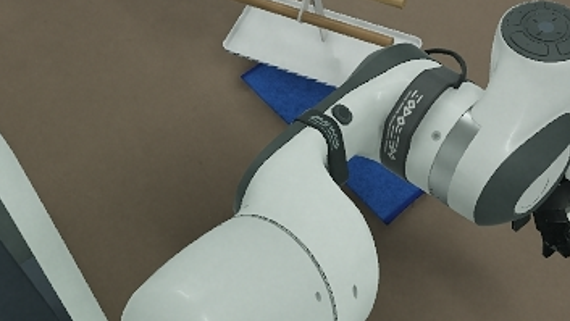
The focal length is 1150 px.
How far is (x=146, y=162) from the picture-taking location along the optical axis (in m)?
1.50

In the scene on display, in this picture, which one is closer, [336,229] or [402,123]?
[336,229]

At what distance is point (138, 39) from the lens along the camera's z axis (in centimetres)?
160.3

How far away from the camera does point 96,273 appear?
1423 millimetres

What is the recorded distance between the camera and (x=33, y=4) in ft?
5.46

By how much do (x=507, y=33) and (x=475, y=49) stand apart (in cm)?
61.0

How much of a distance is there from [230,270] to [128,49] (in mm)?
945

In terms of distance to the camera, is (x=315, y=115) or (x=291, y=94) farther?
(x=291, y=94)

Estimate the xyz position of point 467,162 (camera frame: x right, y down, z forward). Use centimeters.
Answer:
(14.0, 0.1, 89.4)

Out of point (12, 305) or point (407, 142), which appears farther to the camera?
point (12, 305)

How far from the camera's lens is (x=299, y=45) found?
1.50 m

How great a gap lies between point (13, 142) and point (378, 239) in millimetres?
517

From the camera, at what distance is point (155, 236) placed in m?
1.44

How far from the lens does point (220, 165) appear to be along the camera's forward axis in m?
1.48

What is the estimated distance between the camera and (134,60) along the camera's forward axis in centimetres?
158.5

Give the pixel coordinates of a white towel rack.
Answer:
(328, 50)

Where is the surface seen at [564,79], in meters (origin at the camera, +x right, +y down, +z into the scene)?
(0.214, -0.062, 0.889)

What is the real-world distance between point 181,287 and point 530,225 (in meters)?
0.76
